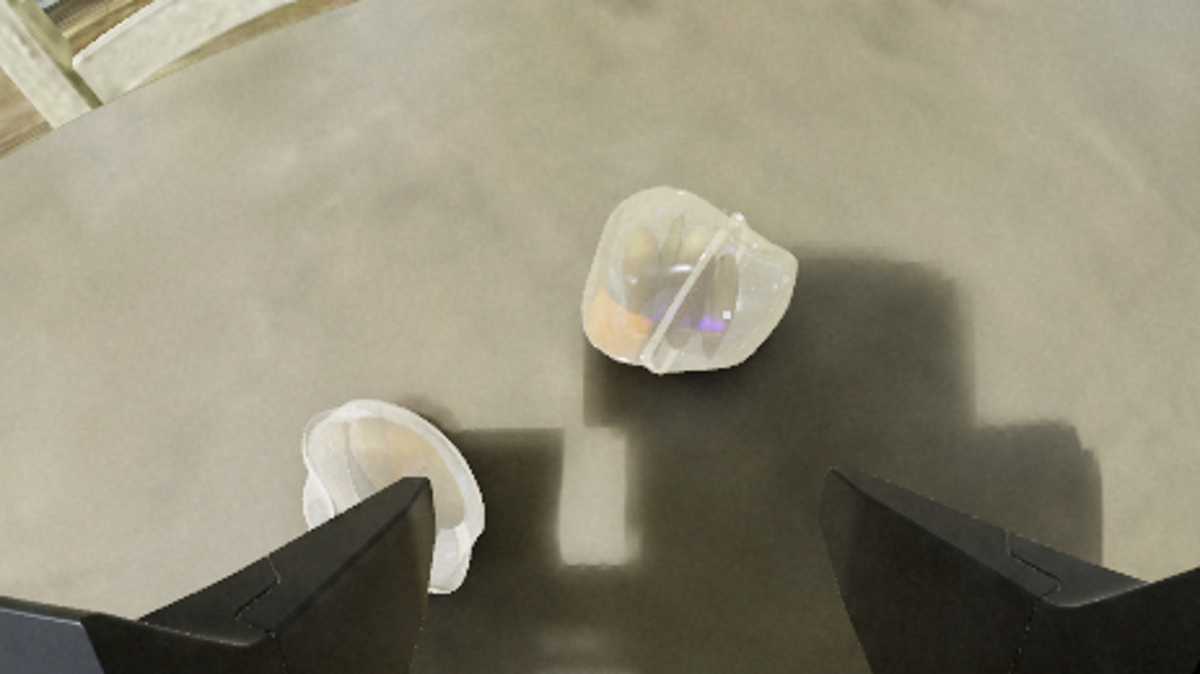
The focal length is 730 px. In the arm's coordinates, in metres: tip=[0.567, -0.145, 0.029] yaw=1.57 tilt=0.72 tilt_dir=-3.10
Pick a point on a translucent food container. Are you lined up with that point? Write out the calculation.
Translucent food container: pixel (646, 291)
Going straight down, the gripper lands at: (621, 555)
Error right in the picture ≈ 0.005 m
Error up in the picture ≈ 0.048 m
Picture right, in the arm's axes = (cos(yaw), sin(yaw)) = (cos(1.57), sin(1.57)) = (0.001, 1.000)
Picture up, in the arm's axes = (-sin(yaw), cos(yaw)) = (-1.000, 0.001)
Move = error right * picture right + error up * picture up = 0.005 * (0.001, 1.000) + 0.048 * (-1.000, 0.001) = (-0.048, 0.005) m
Target = tip + move = (0.567, -0.145) + (-0.048, 0.005) = (0.519, -0.140) m
Length of the move = sqrt((-0.048)^2 + 0.005^2) = 0.048 m
Lined up (within 0.02 m)? 0.048 >= 0.02, so no
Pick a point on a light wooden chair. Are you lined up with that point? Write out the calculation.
Light wooden chair: pixel (29, 50)
Going straight down, the gripper lands at: (621, 555)
Error right in the picture ≈ -0.334 m
Error up in the picture ≈ 0.281 m
Picture right, in the arm's axes = (cos(yaw), sin(yaw)) = (cos(1.57), sin(1.57)) = (0.001, 1.000)
Picture up, in the arm's axes = (-sin(yaw), cos(yaw)) = (-1.000, 0.001)
Move = error right * picture right + error up * picture up = -0.334 * (0.001, 1.000) + 0.281 * (-1.000, 0.001) = (-0.281, -0.334) m
Target = tip + move = (0.567, -0.145) + (-0.281, -0.334) = (0.286, -0.479) m
Length of the move = sqrt((-0.281)^2 + (-0.334)^2) = 0.436 m
Lined up (within 0.02 m)? 0.436 >= 0.02, so no
